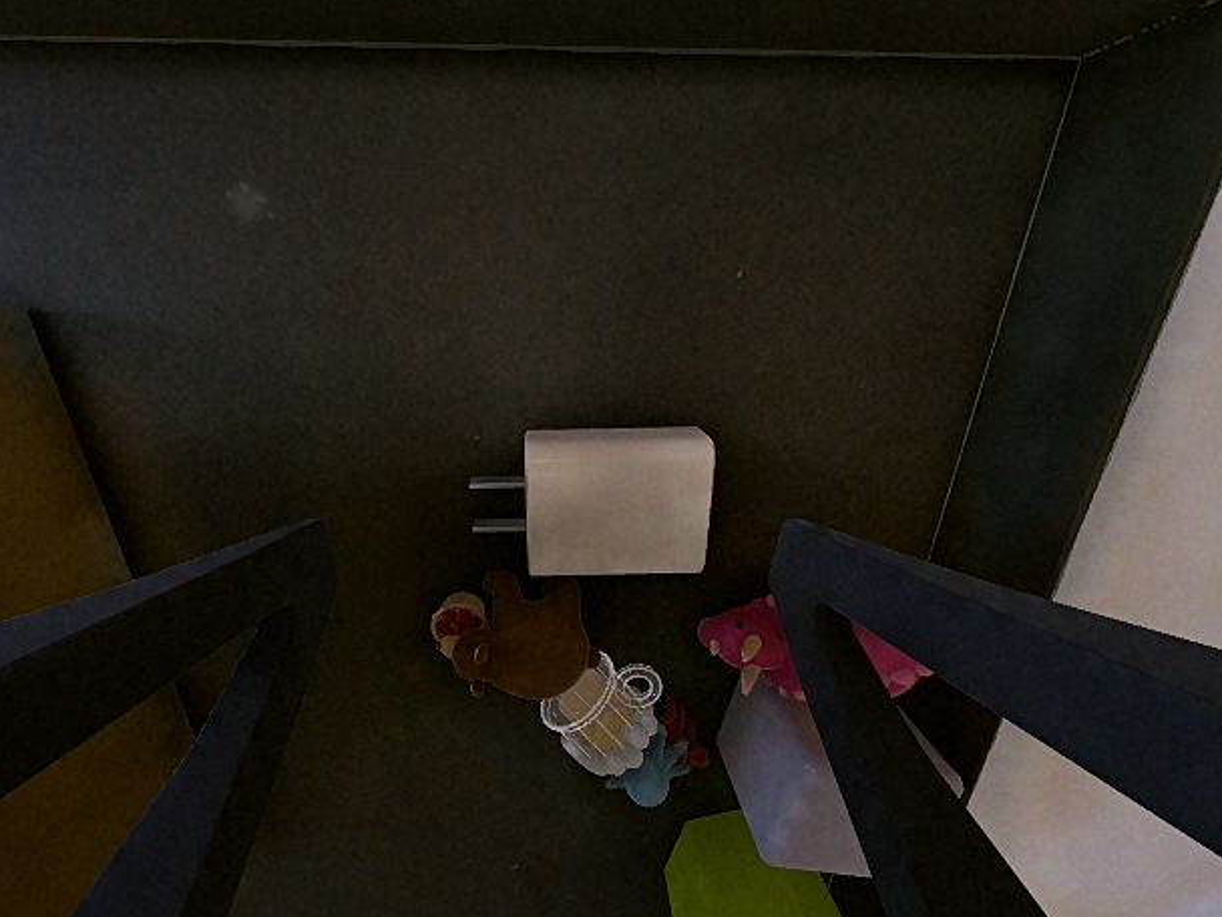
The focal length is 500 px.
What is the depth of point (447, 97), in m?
0.106
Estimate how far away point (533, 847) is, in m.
0.182
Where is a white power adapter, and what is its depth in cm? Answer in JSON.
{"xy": [648, 519], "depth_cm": 11.9}
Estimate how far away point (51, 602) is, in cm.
11.7
